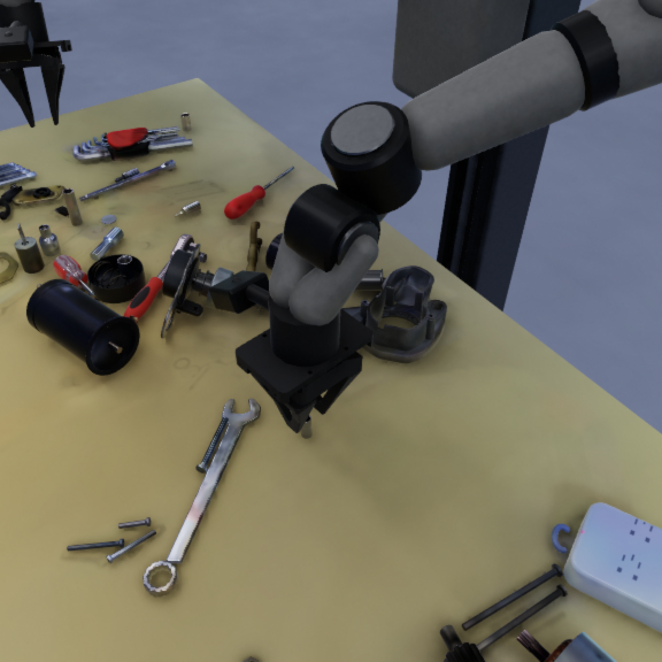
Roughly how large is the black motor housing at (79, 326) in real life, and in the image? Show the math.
True size ≈ 12.4 cm
Endpoints: (28, 299), (133, 355)
Size in the image = √((133 − 28)² + (355 − 299)²) = 119 px
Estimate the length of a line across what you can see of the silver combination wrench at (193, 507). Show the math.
True size ≈ 19.0 cm
Endpoints: (151, 595), (240, 413)
Size in the image = √((240 − 151)² + (595 − 413)²) = 203 px
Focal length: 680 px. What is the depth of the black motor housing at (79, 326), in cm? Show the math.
Depth = focal length × true size / size in the image = 680 × 12.4 / 119 = 70.9 cm
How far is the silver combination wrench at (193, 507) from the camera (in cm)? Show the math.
Depth = focal length × true size / size in the image = 680 × 19.0 / 203 = 63.6 cm
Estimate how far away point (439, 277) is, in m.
0.835
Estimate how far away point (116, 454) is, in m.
0.646
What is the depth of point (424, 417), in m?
0.678
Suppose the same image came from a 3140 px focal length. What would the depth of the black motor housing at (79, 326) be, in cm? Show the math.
Depth = focal length × true size / size in the image = 3140 × 12.4 / 119 = 327.2 cm
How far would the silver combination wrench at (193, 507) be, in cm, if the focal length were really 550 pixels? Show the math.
Depth = focal length × true size / size in the image = 550 × 19.0 / 203 = 51.5 cm
